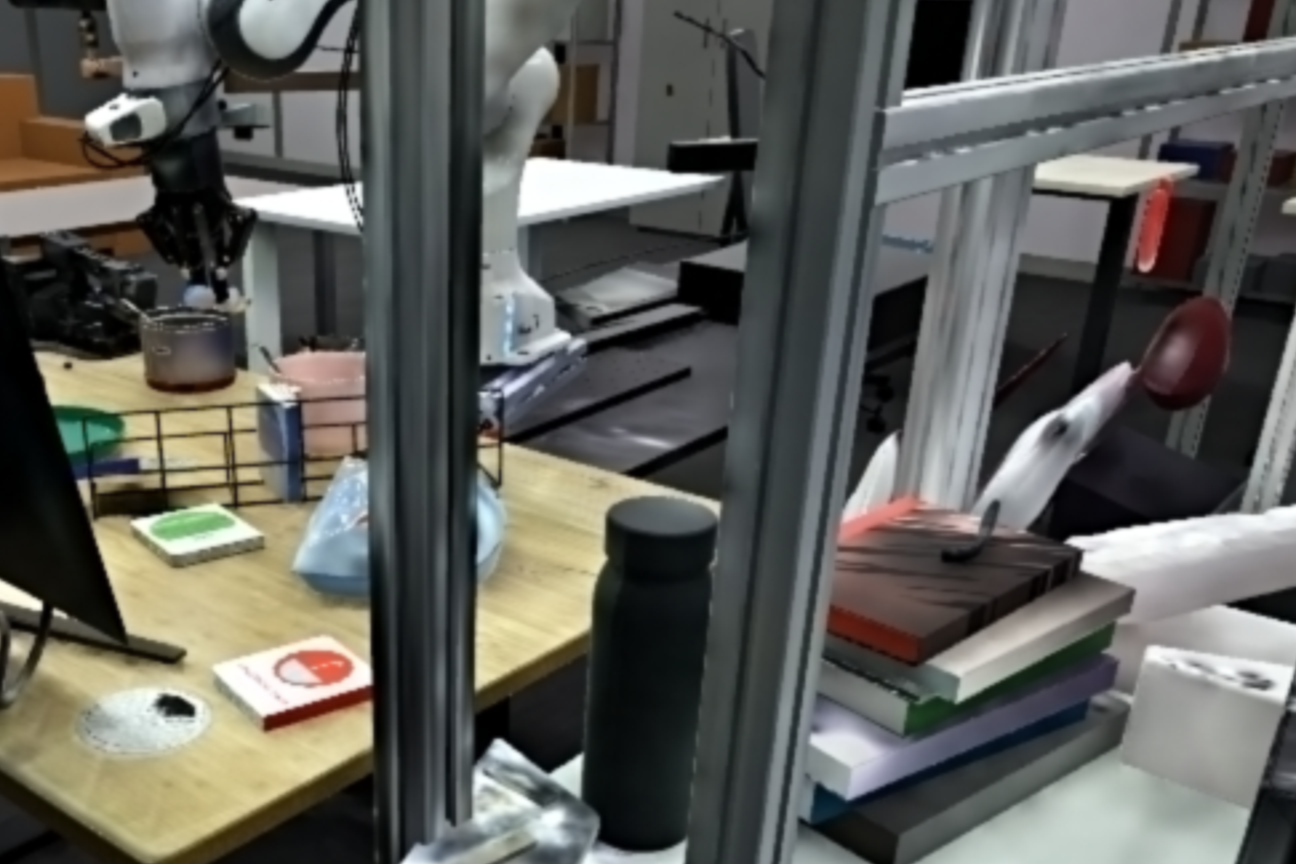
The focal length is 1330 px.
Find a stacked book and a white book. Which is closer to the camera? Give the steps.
Stacked book: at (924, 598), depth ≈ 85.6 cm
White book: at (326, 686), depth ≈ 95.0 cm
Compare the depths: 85.6 < 95.0
Closer: stacked book
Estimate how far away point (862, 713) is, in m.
0.86
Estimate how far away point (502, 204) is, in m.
1.66
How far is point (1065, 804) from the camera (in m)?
0.94
